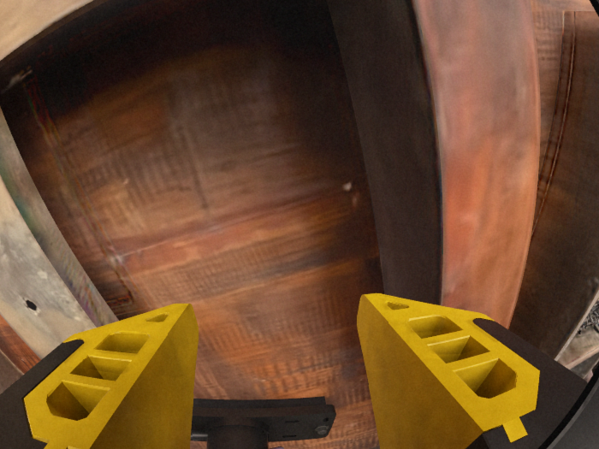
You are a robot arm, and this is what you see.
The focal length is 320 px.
Prompt: Distance from the jaw tips to the spot at pixel (477, 30) along the approach axis?
(1) 2.1cm
(2) 3.2cm
Response: 1

Prompt: Relative to the gripper, is the spot at pixel (284, 323) on the left?
(1) Yes
(2) No
Response: 2

Prompt: in the cam frame, jaws up or down toward the spot at pixel (477, 30)
(1) down
(2) up
Response: 2

Prompt: I want to know how far the spot at pixel (284, 323) is from the camera.
(1) 23.9cm
(2) 11.9cm
Response: 1

